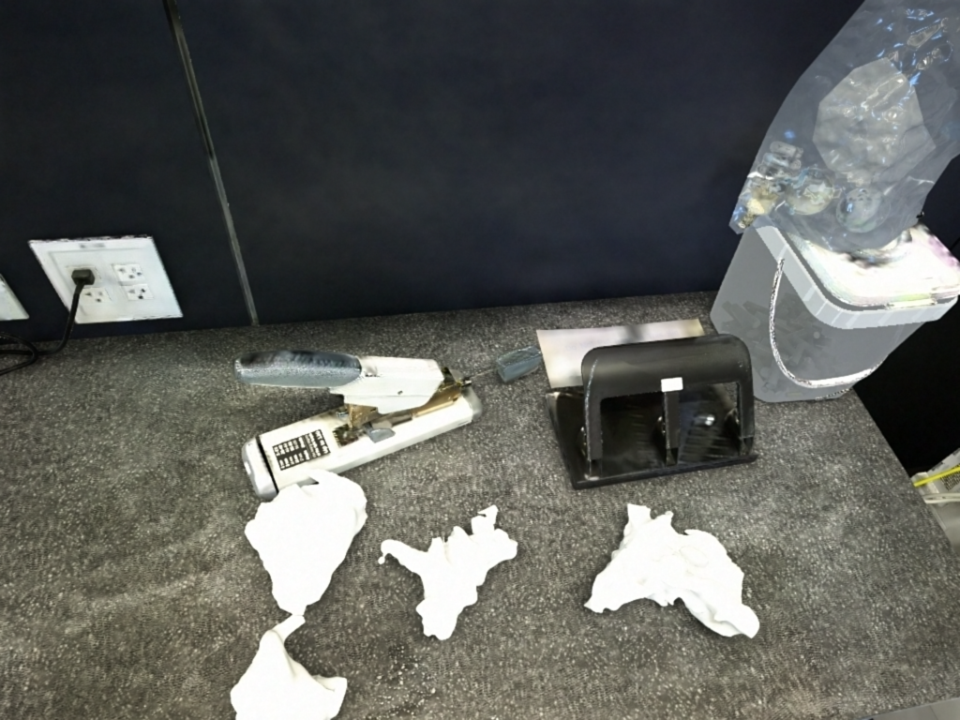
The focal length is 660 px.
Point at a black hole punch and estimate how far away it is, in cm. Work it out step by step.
Pixel: (639, 403)
Edges: (551, 424), (753, 391)
Size in the image = √((753 - 551)² + (424 - 391)²) = 205 px
Actual size ≈ 26.8 cm
Distance = focal length × actual size / size in the image = 660 × 26.8 / 205 = 86.3 cm
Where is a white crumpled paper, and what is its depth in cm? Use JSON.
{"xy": [645, 541], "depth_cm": 78.2}
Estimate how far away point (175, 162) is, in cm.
74.7
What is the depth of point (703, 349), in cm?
85.7
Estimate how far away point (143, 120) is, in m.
0.701
